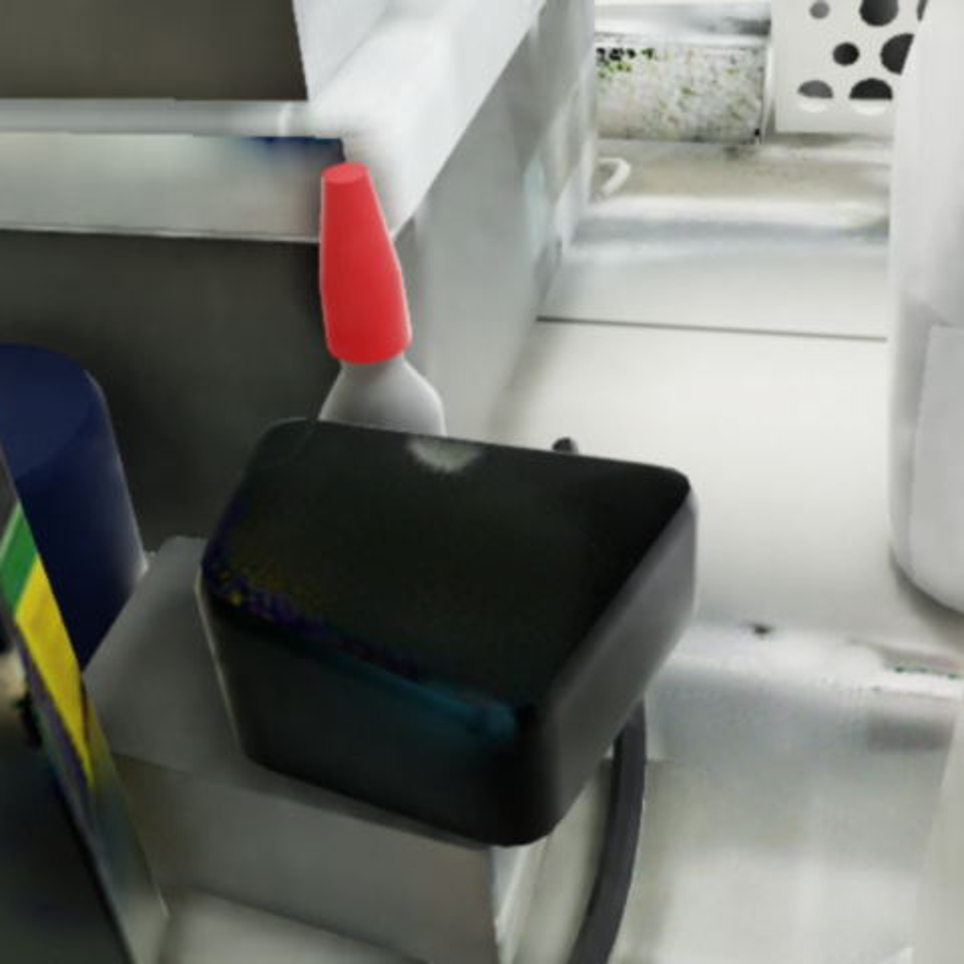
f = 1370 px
the black container @ (478, 585)_width: 8 centimetres
farther one between the black container @ (478, 585) and the white perforated basket @ (808, 61): The white perforated basket
